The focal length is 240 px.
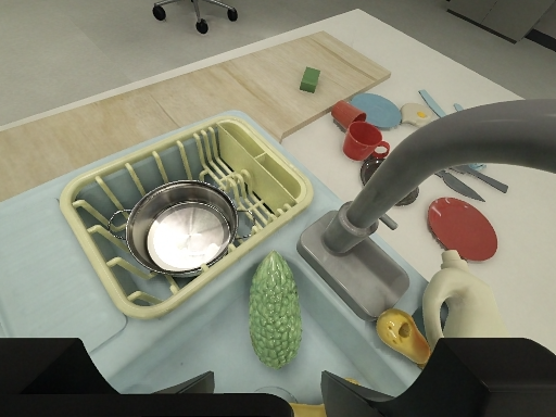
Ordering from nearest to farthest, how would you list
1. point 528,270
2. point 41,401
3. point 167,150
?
1. point 41,401
2. point 167,150
3. point 528,270

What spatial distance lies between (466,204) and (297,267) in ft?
1.12

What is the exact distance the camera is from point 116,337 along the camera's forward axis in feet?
0.51

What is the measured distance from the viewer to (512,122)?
2.49 inches

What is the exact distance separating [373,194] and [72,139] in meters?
0.41

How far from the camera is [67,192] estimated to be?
7.65 inches

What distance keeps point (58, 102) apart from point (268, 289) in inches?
72.12

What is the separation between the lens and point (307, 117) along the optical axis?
0.44 metres

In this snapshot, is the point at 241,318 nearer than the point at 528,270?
Yes

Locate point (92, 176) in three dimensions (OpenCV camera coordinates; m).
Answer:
(-0.157, -0.027, 0.207)

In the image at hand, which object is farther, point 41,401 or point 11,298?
point 11,298

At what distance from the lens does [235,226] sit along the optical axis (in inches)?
9.36

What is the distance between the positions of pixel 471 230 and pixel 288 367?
1.112ft

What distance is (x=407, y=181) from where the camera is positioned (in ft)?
0.33

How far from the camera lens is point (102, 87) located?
58.70 inches

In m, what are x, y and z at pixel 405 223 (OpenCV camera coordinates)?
(0.188, 0.022, 0.361)

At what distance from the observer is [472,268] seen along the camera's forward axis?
337 millimetres
